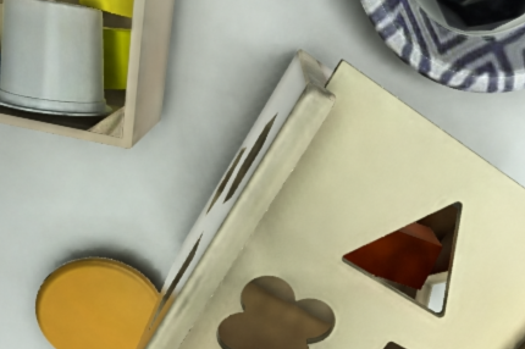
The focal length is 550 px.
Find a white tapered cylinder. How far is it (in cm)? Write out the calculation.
Location: (47, 43)
Endpoints: (49, 113), (65, 2)
Apparent size = √((65 - 49)² + (113 - 2)²) = 112 px
True size ≈ 4.6 cm
Distance from the camera = focal length × true size / apparent size = 550 × 4.6 / 112 = 22.6 cm
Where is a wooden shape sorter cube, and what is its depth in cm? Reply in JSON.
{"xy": [271, 347], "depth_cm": 28.8}
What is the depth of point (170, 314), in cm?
19.5
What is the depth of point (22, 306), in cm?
34.2
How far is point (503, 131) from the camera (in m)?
0.324
